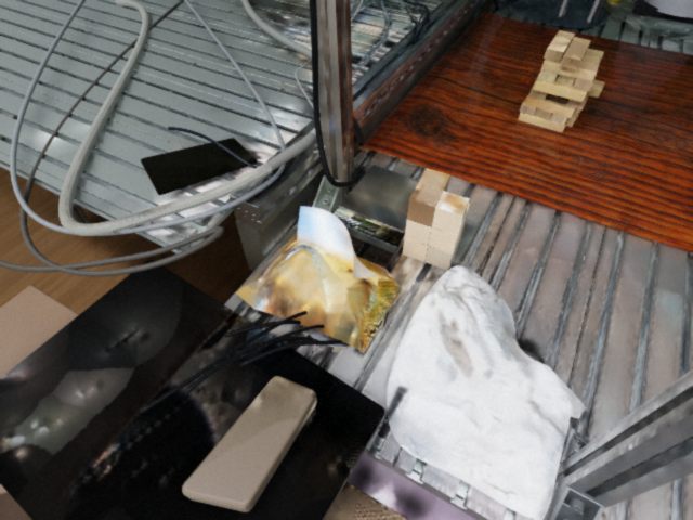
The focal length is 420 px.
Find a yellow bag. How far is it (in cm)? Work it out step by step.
Pixel: (285, 282)
Opposite edges: (278, 250), (378, 324)
Span in the image = sqrt((378 - 278)^2 + (324 - 250)^2) = 124 px
Actual span ≈ 14.5 cm
Depth = focal length * actual span / span in the image = 420 * 14.5 / 124 = 49.1 cm
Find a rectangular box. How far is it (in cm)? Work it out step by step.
Pixel: (284, 417)
Opposite edges: (230, 427), (278, 467)
Span in the image = sqrt((278 - 230)^2 + (467 - 427)^2) = 62 px
Actual span ≈ 5.1 cm
Depth = focal length * actual span / span in the image = 420 * 5.1 / 62 = 34.5 cm
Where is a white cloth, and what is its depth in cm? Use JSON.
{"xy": [460, 325], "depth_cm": 44.9}
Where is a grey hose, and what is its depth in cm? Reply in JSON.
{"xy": [304, 49], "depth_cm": 66.0}
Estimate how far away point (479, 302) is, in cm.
46.3
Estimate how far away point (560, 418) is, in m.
0.386
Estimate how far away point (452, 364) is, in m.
0.423
